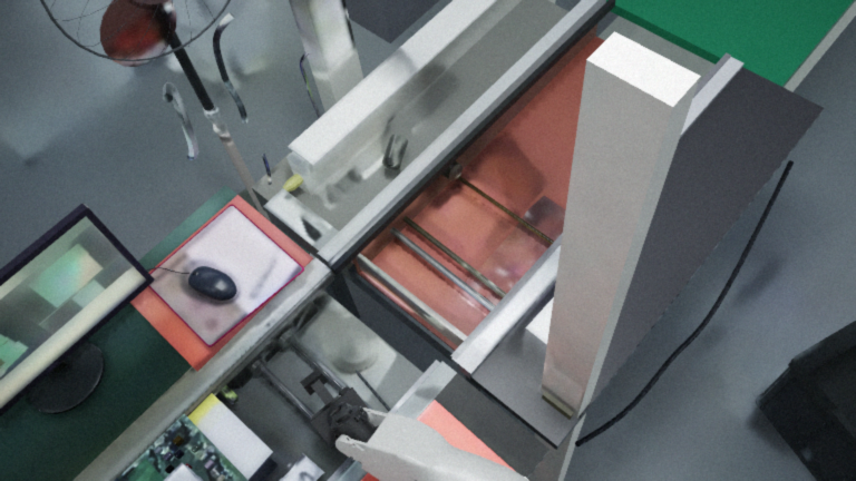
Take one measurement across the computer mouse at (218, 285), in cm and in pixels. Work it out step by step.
Physical size ≈ 10.7 cm
Edges: (191, 272), (235, 294)
Size in the image = √((235 - 191)² + (294 - 272)²) = 49 px
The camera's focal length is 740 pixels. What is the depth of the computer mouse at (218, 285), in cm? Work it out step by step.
Depth = focal length × physical size / size in the image = 740 × 10.7 / 49 = 161.6 cm
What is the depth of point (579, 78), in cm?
204.1
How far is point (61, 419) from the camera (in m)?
1.491
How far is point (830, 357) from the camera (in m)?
2.288
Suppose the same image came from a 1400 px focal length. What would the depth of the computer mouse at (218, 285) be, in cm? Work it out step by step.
Depth = focal length × physical size / size in the image = 1400 × 10.7 / 49 = 305.7 cm
